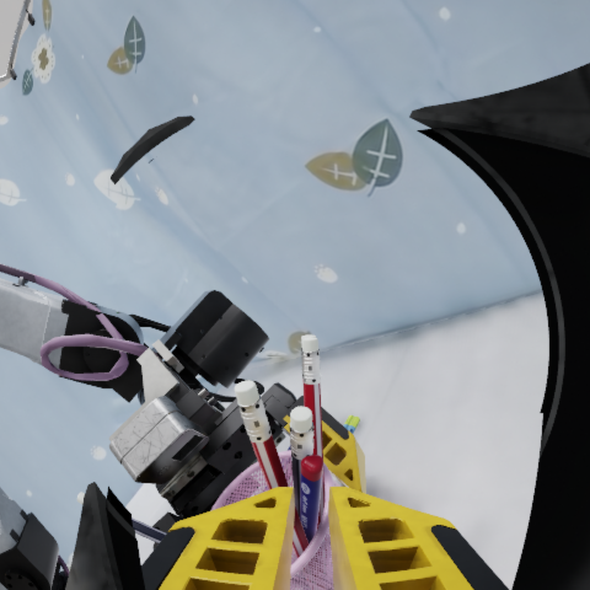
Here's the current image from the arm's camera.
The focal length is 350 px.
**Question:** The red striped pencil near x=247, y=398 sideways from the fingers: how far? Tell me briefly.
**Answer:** Should be 1.8 centimetres left.

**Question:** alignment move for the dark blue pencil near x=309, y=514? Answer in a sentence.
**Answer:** Move the gripper 0.1 centimetres left and 2.4 centimetres down.

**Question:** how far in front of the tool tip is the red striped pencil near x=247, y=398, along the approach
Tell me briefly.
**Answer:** 1.2 centimetres along the approach axis.

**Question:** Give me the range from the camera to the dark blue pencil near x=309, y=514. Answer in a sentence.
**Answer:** Its depth is about 11.0 centimetres.

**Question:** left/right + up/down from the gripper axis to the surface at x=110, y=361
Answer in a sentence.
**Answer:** In the tool frame, pointing the fingers straight at the surface at x=110, y=361 calls for a shift of 14.6 centimetres left and 2.7 centimetres down.

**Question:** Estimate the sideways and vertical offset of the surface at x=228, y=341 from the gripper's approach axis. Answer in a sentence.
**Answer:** In the gripper's frame, pointing the fingers straight at the surface at x=228, y=341 calls for a shift of 6.6 centimetres left and 3.0 centimetres down.

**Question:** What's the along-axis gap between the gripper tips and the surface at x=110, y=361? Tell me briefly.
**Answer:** 13.1 centimetres or so.

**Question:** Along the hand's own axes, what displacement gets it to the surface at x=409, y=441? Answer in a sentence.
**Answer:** In the gripper's own frame, the offset from the fingertips to the surface at x=409, y=441 is 8.1 centimetres right, 10.2 centimetres down and 14.0 centimetres forward.

